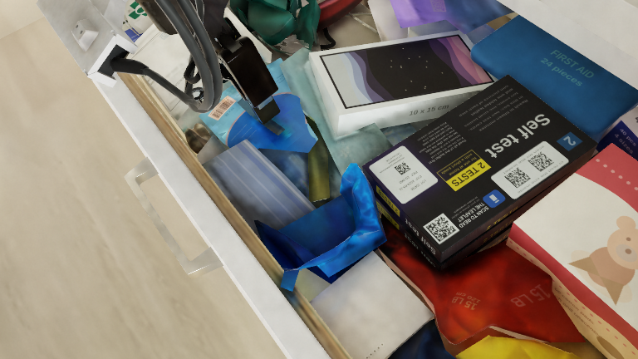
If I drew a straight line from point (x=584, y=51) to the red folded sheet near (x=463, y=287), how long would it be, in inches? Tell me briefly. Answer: It's about 9.5 inches.
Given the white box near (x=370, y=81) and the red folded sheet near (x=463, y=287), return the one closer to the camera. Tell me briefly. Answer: Going with the red folded sheet.
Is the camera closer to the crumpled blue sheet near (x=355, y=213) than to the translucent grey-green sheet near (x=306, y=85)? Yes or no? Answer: Yes
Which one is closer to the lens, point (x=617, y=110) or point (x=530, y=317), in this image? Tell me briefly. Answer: Closer: point (x=530, y=317)
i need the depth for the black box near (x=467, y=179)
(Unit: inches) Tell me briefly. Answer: Looks like 18.7 inches.
